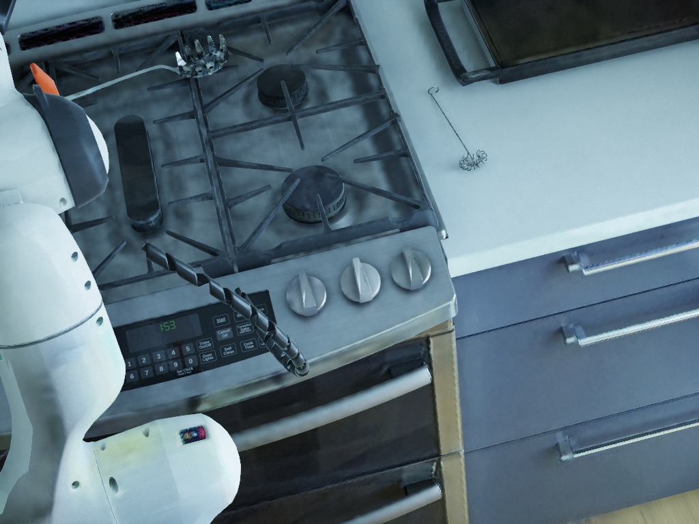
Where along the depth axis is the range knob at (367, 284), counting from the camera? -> 1.57 metres
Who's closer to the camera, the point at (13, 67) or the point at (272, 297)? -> the point at (272, 297)
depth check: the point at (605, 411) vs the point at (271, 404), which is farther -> the point at (605, 411)
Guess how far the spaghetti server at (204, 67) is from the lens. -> 1.85 metres
